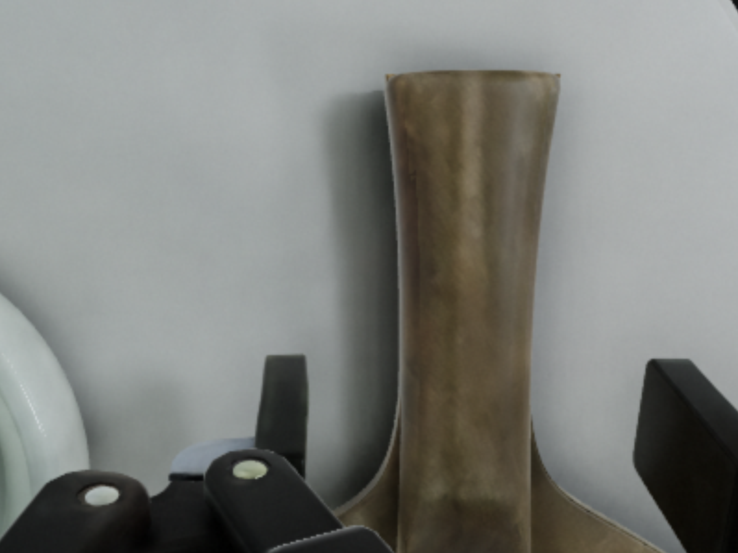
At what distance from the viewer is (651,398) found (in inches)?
6.48

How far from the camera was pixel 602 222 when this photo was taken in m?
0.204

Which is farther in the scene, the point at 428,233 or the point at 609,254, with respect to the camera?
the point at 609,254

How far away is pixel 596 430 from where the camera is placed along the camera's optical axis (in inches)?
8.16

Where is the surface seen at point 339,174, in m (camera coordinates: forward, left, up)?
(0.200, 0.006, 0.021)

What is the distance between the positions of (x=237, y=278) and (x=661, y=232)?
0.089 m

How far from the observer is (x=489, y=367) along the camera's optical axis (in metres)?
0.181

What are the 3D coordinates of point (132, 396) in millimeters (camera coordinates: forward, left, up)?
(200, 51, -26)

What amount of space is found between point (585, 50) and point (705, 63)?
2.5 centimetres

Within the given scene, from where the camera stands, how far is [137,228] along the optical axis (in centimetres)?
19.7

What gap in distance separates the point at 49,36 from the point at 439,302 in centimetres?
9.8

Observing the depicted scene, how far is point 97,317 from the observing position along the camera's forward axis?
0.198m

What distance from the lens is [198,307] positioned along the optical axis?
0.199 metres

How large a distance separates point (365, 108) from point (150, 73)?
0.045m

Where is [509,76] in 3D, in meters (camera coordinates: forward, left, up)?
(0.176, -0.025, 0.036)

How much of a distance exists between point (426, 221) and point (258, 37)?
0.179ft

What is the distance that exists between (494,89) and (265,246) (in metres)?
0.058

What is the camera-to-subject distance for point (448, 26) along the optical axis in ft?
0.654

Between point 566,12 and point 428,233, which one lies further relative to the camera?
point 566,12

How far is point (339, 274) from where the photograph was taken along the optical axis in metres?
0.201
